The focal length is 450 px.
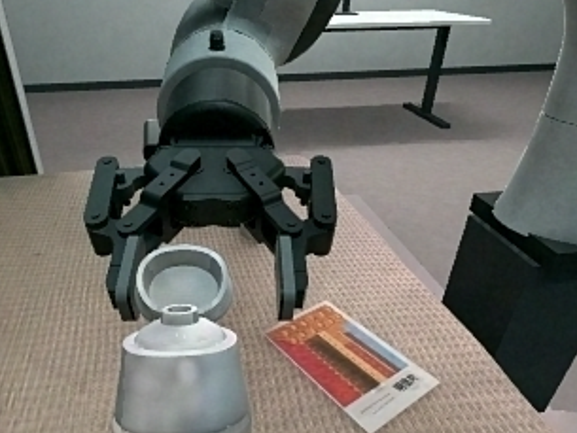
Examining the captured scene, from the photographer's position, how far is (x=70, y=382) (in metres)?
0.368

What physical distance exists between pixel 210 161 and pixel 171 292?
0.140 meters

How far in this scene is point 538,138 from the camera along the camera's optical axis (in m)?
0.606

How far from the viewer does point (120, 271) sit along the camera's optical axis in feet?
0.636

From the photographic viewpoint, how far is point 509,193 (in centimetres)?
64.6

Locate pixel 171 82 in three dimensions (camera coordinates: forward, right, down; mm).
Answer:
(301, -82, -87)

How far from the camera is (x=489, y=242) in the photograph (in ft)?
2.200

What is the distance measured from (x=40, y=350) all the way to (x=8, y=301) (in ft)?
0.328

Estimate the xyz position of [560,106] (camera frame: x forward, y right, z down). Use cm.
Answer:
(57.3, 30.4, -11.9)

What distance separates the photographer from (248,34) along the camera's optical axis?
33.6 centimetres

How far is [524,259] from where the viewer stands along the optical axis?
1.990ft

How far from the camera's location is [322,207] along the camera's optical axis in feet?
0.779

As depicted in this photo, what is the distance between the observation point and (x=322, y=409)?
368mm

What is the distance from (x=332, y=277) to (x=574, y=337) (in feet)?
1.305

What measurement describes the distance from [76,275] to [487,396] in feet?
1.479

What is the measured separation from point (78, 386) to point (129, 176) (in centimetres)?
22.5

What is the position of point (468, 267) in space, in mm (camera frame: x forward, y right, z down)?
(717, 264, 85)
